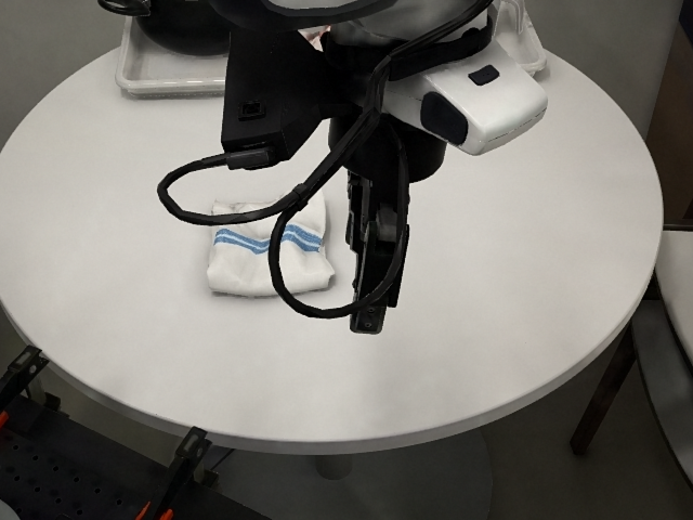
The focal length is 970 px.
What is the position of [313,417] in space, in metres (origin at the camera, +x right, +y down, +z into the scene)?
(-0.035, 0.168, 1.027)

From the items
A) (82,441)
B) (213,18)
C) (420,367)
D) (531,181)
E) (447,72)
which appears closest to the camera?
(447,72)

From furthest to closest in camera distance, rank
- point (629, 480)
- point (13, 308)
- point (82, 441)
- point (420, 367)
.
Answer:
1. point (629, 480)
2. point (13, 308)
3. point (420, 367)
4. point (82, 441)

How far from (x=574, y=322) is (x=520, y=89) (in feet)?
2.070

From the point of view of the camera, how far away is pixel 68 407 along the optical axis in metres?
1.976

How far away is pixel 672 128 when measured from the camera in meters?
1.971

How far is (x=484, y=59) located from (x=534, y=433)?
58.26 inches

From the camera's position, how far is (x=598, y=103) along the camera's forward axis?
1.436m

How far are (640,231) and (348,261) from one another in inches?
14.86

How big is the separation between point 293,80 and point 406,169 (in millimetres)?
84

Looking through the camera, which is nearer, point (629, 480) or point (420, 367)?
point (420, 367)

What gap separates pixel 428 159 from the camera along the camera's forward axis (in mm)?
583

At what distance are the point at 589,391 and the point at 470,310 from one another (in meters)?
0.952

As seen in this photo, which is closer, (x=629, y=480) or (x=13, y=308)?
(x=13, y=308)

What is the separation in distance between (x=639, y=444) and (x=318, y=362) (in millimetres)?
1047

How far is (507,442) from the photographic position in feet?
6.248

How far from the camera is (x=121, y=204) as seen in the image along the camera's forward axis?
1278 mm

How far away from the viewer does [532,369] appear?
1.071 meters

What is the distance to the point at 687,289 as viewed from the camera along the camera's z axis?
54.69 inches

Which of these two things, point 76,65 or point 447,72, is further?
point 76,65

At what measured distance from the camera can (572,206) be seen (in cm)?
126.9

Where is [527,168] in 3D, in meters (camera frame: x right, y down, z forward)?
(0.249, -0.126, 1.327)

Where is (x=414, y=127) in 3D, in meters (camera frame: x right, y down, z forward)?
(0.039, -0.077, 0.559)
